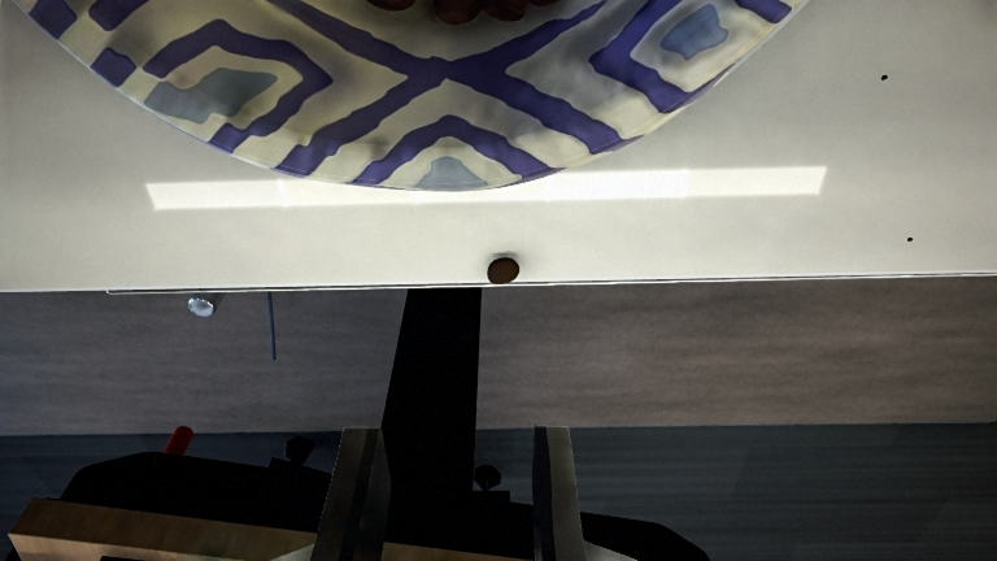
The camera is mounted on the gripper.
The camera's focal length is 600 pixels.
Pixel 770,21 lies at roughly 9.6 cm from the camera.
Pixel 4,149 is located 14.0 cm from the end effector's fingertips.
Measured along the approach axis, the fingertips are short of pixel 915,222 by 6.0 cm.
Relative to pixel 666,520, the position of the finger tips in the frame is higher.
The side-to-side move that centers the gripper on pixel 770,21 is 5.2 cm right.
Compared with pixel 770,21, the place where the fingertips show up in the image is lower.
